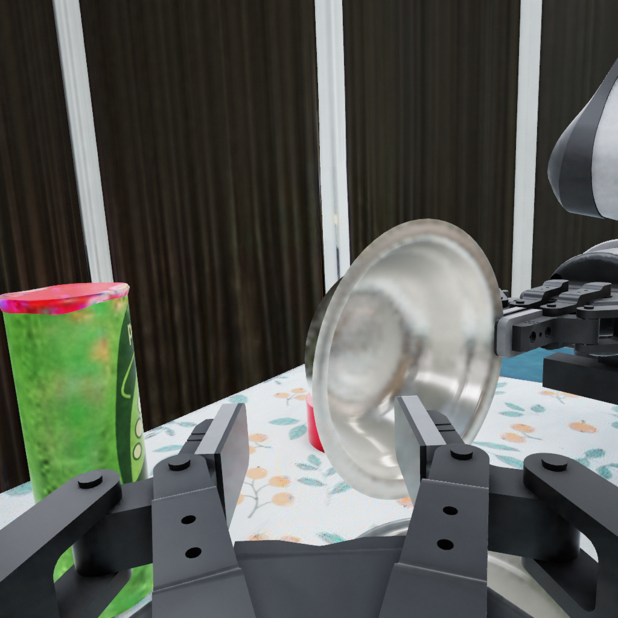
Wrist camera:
- Let me know the depth of the surface at column 267, row 152. I need it in cm. Number only.
= 94.0
- Let me know the depth of the surface at column 524, row 404. I need it in cm. Number only.
= 57.9
- Let me know the depth of the surface at column 235, row 343. I need it in cm. Number only.
= 102.3
- Let me know the depth of the surface at column 47, row 365. I need it in cm. Number only.
= 25.6
- Let me know the depth of the surface at column 343, row 206. I need it in cm. Number only.
= 94.4
- Let me know the depth of the surface at column 234, row 527. I need it in cm. Number only.
= 36.9
- What is the depth value of the surface at column 442, row 330? I need it in cm. Number only.
= 27.7
